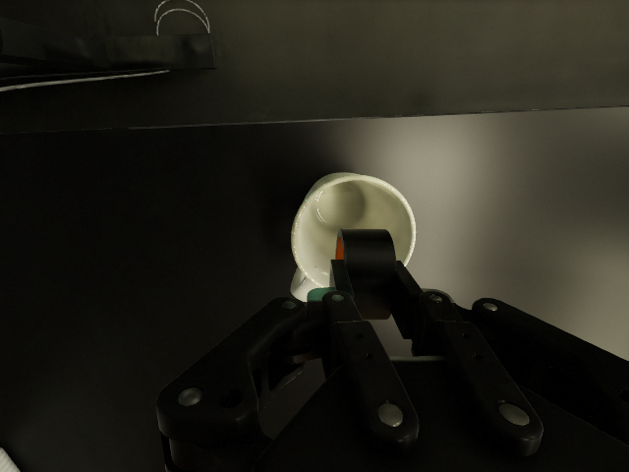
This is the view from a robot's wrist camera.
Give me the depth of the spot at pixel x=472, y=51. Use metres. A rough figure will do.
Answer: 0.94 meters
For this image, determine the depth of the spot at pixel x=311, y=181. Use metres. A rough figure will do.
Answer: 0.31 meters
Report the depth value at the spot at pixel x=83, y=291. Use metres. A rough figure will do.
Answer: 0.34 meters
